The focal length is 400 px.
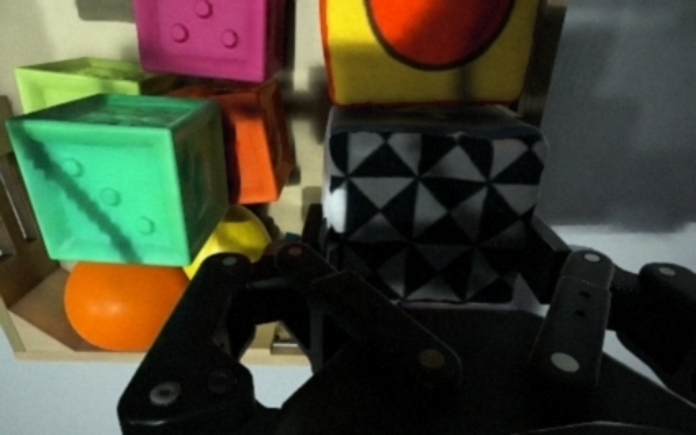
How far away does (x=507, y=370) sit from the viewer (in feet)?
0.27

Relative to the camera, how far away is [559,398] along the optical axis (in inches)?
2.91

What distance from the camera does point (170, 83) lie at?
8.40 inches

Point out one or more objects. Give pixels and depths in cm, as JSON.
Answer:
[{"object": "green cube", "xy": [154, 151], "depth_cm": 13.5}]

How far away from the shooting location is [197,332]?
0.288 feet

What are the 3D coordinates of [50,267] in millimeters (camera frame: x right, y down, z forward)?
(-202, 34, 270)

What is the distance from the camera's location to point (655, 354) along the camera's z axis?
4.58 inches

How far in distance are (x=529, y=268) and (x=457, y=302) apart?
1.20 inches

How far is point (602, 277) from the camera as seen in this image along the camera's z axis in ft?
0.37

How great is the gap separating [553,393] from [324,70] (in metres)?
0.19

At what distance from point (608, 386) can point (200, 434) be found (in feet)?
0.26

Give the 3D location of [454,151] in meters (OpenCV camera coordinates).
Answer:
(0.036, -0.022, 0.135)

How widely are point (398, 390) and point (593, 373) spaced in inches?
1.44

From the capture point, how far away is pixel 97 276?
21.5 centimetres

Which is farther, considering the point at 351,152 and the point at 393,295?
the point at 393,295

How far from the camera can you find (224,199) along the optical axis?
0.632 ft

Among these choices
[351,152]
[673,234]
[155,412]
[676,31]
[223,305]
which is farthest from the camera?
[673,234]

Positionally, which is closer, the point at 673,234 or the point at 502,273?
the point at 502,273
